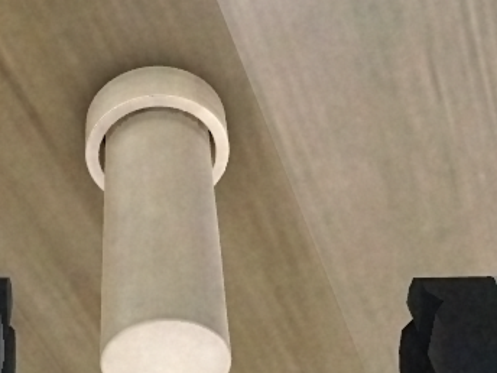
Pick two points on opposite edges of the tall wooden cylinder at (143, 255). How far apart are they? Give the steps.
Real size ≈ 2.8 cm
Edge pixels: (102, 255), (220, 255)
Size in pixels = 220 - 102 = 118 px
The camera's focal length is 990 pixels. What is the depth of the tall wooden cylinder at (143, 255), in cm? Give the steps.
Distance from the camera = focal length * real size / size in pixels = 990 * 2.8 / 118 = 23.5 cm
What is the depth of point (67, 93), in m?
0.279
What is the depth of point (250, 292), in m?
0.333
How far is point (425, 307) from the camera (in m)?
0.126
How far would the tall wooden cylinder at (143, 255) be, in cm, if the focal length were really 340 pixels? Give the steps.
Distance from the camera = focal length * real size / size in pixels = 340 * 2.8 / 118 = 8.1 cm
